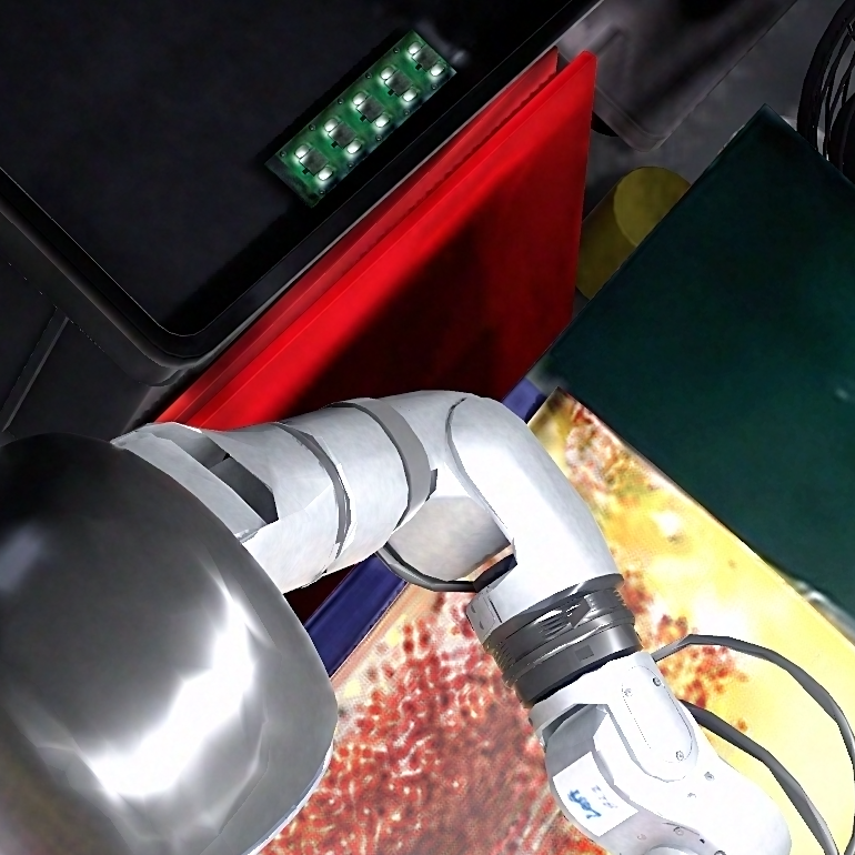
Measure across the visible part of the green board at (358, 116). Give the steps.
Physical span ≈ 4.1 cm
Edges: (339, 95), (382, 142)
Span in the image = √((382 − 339)² + (142 − 95)²) = 64 px
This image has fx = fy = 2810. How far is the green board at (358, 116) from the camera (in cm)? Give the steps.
Depth = focal length × physical span ÷ span in the image = 2810 × 4.1 ÷ 64 = 180.0 cm
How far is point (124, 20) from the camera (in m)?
1.804
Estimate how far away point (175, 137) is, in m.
1.789
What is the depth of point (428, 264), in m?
2.032
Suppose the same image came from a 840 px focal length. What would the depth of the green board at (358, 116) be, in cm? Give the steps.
Depth = focal length × physical span ÷ span in the image = 840 × 4.1 ÷ 64 = 53.8 cm
